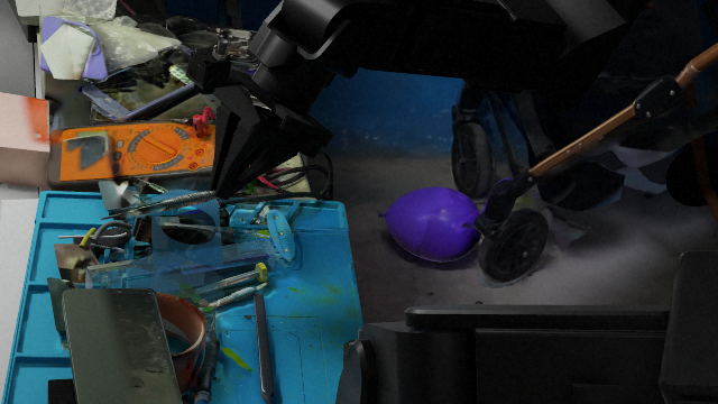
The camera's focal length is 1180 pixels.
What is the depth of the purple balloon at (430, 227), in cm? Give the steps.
True size ≈ 17.2 cm
Edge pixels: (402, 247), (471, 199)
Size in the image = √((471 - 402)² + (247 - 199)²) = 84 px
Distance = focal length · true size / size in the image = 1180 · 17.2 / 84 = 241.6 cm
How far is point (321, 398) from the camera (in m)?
0.986
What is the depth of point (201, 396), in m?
0.952
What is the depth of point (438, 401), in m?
0.616
